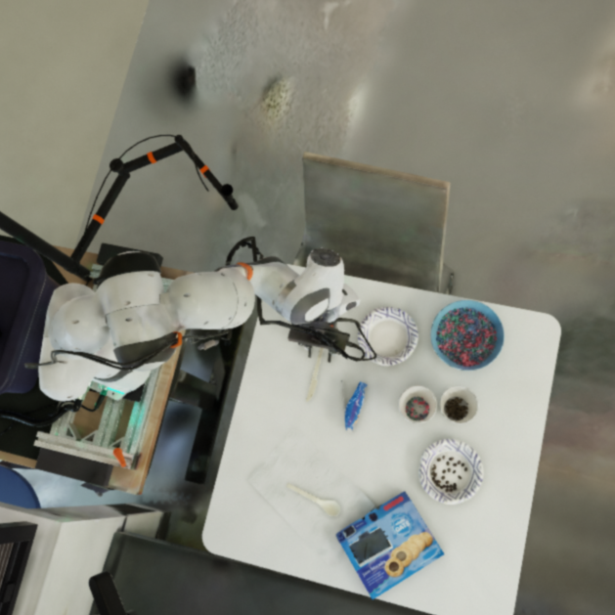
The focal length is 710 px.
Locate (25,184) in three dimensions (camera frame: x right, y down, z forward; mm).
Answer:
(-1166, -510, 2949)

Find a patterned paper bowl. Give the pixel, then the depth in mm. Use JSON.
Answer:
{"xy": [468, 491], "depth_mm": 1683}

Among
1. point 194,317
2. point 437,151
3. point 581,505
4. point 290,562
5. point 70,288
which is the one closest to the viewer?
point 194,317

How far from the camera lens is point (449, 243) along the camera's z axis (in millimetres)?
2639

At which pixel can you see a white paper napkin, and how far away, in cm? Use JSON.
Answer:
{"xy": [273, 474], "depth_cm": 178.3}

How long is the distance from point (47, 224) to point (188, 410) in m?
0.982

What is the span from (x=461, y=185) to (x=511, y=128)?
29.7 cm

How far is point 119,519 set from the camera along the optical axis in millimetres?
2095

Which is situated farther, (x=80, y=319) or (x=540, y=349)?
(x=540, y=349)

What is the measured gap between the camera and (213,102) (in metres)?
2.923

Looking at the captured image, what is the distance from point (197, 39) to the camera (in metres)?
3.007

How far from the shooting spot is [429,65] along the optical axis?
9.279 feet

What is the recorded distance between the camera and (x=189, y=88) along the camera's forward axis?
295.4 cm

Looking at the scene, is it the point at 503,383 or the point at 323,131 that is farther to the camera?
the point at 323,131

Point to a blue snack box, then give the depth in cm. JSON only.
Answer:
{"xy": [390, 538], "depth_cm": 166.9}

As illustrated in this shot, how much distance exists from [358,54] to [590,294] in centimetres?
131.4

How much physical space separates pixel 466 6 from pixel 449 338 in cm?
172.7

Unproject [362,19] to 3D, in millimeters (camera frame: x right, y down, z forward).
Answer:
(225, -1184, 2922)

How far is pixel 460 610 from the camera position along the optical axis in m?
1.652

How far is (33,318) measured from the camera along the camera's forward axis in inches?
71.79

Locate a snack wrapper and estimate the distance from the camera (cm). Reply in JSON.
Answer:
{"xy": [354, 411], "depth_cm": 175.7}
